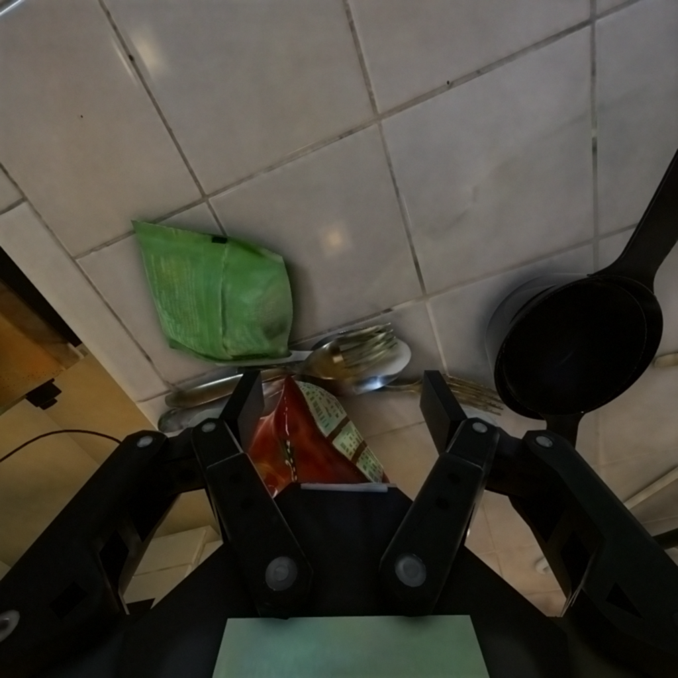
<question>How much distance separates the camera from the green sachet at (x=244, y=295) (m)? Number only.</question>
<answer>0.194</answer>
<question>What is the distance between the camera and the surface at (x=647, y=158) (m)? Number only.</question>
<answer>0.180</answer>
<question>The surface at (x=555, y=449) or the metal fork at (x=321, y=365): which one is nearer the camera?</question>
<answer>surface at (x=555, y=449)</answer>
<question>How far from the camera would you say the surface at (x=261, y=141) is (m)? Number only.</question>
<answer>0.179</answer>
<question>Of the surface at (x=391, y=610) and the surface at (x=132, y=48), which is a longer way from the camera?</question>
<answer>surface at (x=132, y=48)</answer>
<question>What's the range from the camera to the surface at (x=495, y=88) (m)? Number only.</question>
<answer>0.167</answer>
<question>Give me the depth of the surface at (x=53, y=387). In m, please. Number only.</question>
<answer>0.434</answer>
